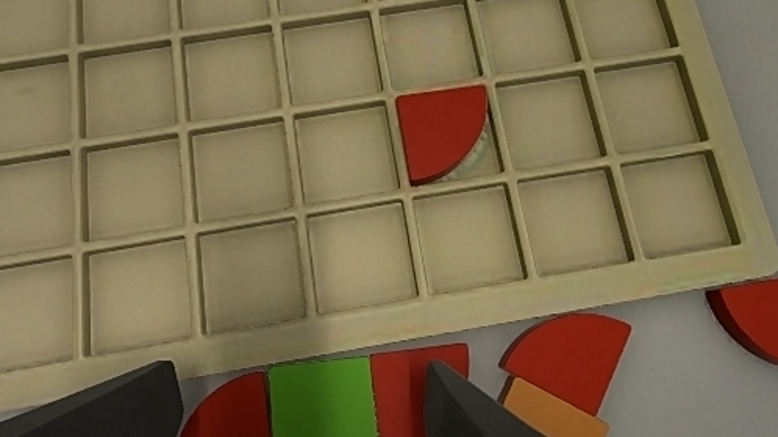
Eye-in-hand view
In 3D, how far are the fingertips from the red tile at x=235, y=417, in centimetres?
2.4 cm
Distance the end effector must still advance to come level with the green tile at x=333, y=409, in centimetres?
0.7 cm
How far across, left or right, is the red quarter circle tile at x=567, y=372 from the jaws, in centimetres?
right 6.2 cm
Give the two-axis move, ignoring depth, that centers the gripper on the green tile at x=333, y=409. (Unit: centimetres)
right 0.6 cm, then down 1.3 cm
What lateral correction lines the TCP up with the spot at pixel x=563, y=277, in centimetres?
right 6.3 cm
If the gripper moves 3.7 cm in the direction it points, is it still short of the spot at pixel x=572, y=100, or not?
yes
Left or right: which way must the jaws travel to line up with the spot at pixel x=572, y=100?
right
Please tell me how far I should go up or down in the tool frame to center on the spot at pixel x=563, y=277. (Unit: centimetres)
up 1.4 cm
